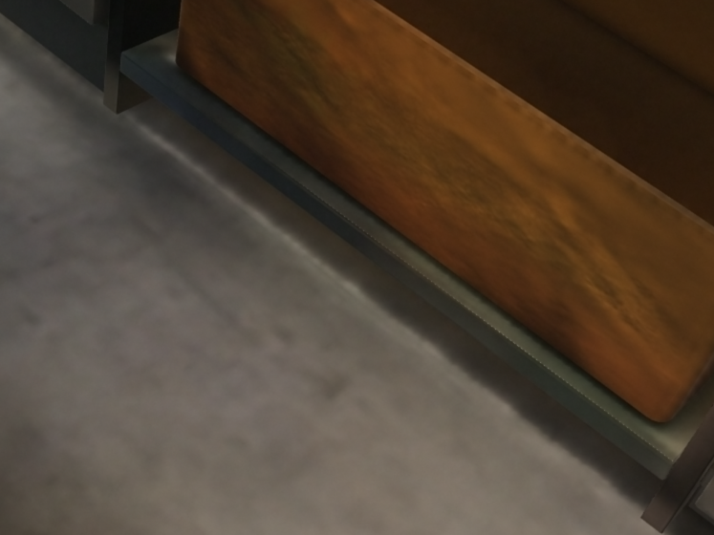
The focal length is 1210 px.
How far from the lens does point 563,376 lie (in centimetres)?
50.1

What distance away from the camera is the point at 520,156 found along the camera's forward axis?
470 millimetres

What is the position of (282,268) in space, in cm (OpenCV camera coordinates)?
(-3.5, 0.1, 57.0)

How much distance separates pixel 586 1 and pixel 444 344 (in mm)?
252

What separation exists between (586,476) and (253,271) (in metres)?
0.18

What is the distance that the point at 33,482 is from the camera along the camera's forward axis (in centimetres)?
46.3

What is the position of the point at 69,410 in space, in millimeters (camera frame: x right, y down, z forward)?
(-116, 57, 490)

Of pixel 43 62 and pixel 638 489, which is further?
pixel 43 62

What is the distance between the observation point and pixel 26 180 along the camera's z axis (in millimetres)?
579

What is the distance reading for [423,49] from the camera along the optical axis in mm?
478

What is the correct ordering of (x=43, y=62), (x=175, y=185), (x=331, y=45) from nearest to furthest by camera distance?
(x=331, y=45) < (x=175, y=185) < (x=43, y=62)

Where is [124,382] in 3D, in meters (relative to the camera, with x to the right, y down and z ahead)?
(-0.096, 0.048, 0.505)

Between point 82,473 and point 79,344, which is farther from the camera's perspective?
point 79,344

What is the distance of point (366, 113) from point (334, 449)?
0.469 feet

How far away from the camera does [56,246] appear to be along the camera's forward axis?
21.75 inches

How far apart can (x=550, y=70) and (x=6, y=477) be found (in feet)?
1.17

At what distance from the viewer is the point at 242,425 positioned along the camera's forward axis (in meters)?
0.50

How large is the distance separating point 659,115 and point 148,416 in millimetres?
319

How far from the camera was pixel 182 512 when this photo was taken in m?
0.47

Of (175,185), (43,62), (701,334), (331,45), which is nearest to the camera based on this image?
(701,334)

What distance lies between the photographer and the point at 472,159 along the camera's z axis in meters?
0.49

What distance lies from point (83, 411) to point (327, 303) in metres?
0.13

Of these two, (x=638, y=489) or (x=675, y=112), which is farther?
(x=675, y=112)
